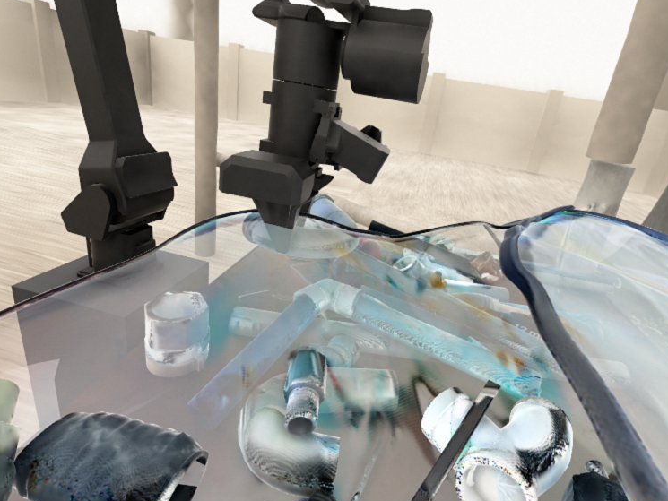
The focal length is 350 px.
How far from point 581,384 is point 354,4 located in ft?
0.863

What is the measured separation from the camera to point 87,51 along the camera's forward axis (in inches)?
13.27

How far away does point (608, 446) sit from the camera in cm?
8.1

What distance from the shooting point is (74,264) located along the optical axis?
0.463 metres

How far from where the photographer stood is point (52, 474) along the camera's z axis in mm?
205

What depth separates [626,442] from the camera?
79 millimetres

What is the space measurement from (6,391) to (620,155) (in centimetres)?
142.8

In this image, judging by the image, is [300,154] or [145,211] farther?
[145,211]

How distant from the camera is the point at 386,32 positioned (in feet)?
0.796

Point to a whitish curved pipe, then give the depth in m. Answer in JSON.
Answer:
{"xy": [272, 444], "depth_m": 0.230}

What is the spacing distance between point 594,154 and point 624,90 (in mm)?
208

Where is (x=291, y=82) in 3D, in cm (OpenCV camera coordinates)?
(-3.4, -14.5, 28.5)

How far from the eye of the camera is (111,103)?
357 millimetres

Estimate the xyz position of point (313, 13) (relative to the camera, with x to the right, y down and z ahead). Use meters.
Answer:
(-0.015, -0.193, 0.265)

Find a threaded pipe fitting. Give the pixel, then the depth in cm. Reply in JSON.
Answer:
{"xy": [299, 418], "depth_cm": 24.2}

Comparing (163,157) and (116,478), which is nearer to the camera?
(116,478)

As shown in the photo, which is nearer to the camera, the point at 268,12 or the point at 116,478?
the point at 116,478

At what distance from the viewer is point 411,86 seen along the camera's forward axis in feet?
0.822

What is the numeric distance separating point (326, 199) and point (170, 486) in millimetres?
313
